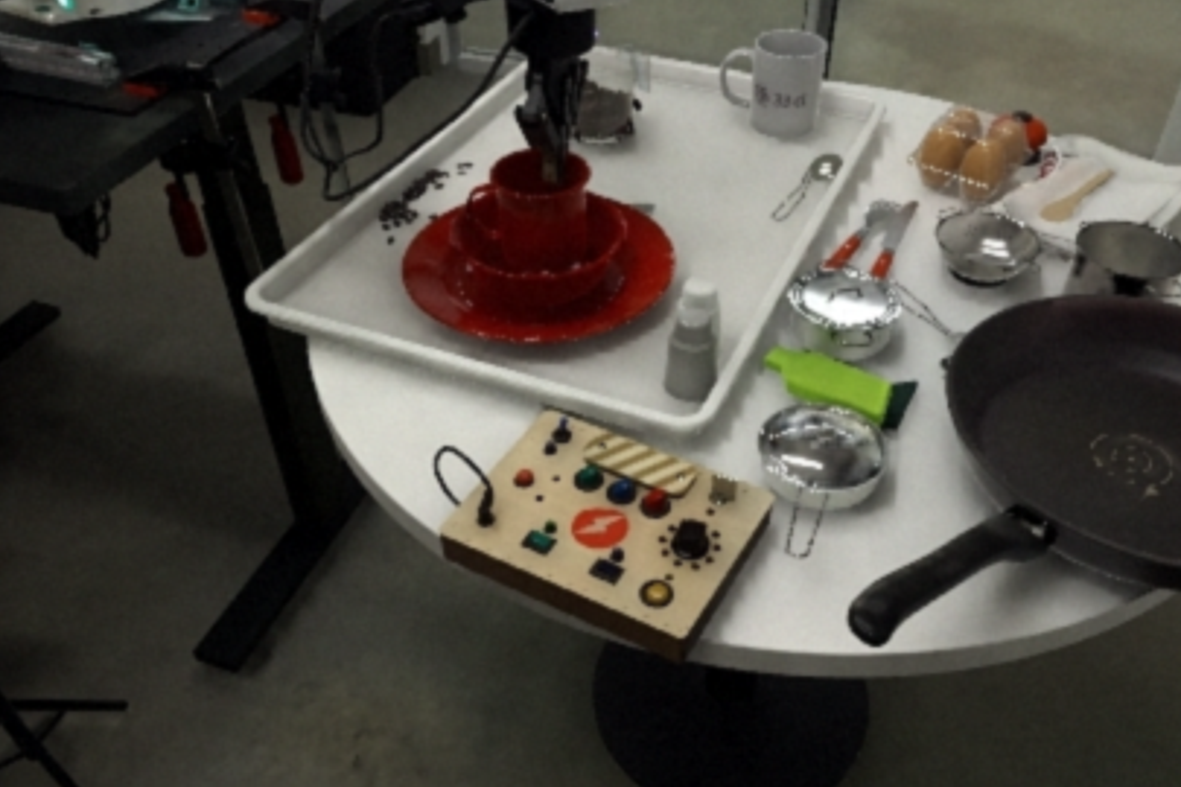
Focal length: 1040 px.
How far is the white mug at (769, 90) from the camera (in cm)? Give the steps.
Physical size ≈ 12.0 cm
Edge pixels: (763, 133), (778, 29)
Size in the image = sqrt((778 - 763)^2 + (133 - 29)^2) = 105 px
Depth = focal length * physical size / size in the image = 1040 * 12.0 / 105 = 118.9 cm
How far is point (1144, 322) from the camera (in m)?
0.892
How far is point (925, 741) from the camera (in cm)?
145.9
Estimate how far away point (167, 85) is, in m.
1.060
